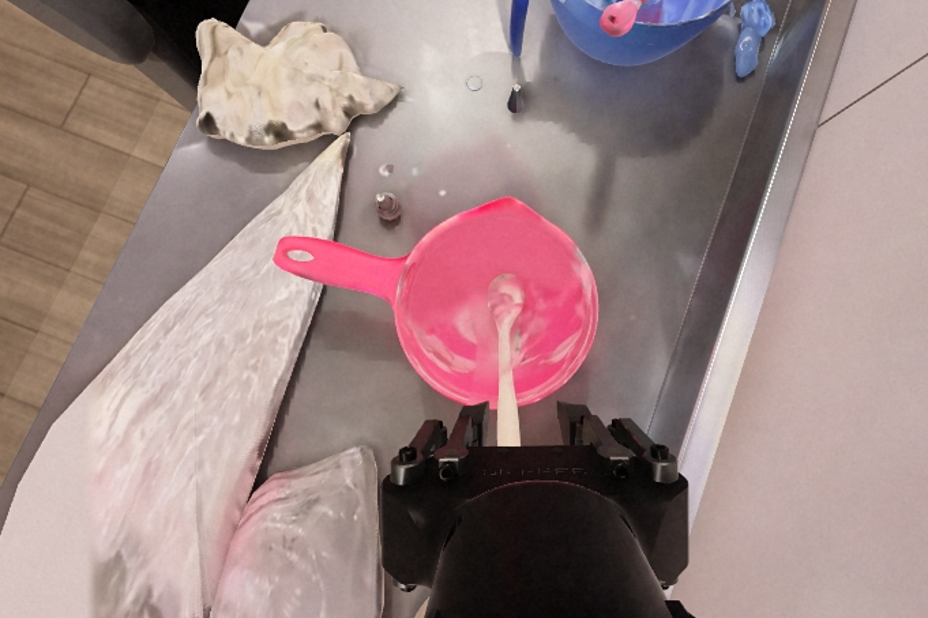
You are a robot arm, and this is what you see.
- left or right of the jaws: the point at column 307, row 306
= left
- Is the spoon at column 499, row 300 right of the gripper or left of it?
= left
- The crumpled white cloth at column 316, row 80, left or right of the fingertips, and how much? (in millimeters) Positive means right.
= -204
- sideways + vertical offset from gripper axis to the pink bowl at column 541, row 259
(in millimeters) Count right and up as positive.
= 24, 106
- You're looking through the wrist camera. How would you move to aim straight at the white piping bag at column 181, row 478? (in millimeters) Count right and up as positive.
= -299, -93
- What is the fingertip distance to the point at column 207, row 522? (in millimeters)
= 322
